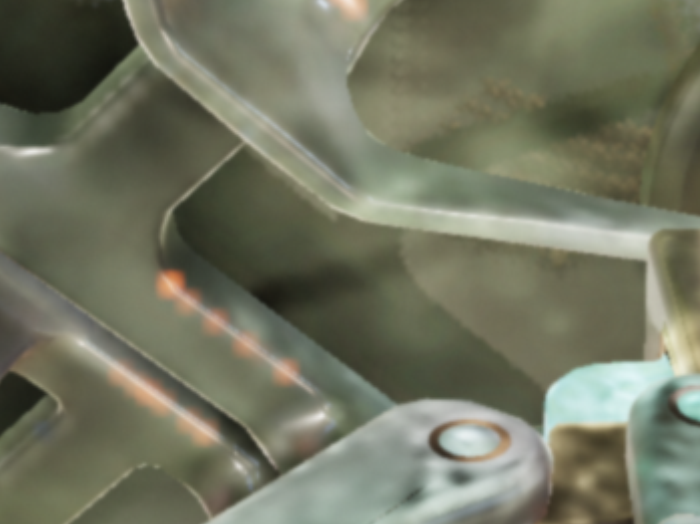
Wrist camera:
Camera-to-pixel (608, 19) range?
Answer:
The camera is 272 mm from pixel (608, 19).
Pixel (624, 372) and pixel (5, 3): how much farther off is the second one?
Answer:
About 136 mm.
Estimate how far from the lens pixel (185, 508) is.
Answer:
Its depth is about 342 mm.
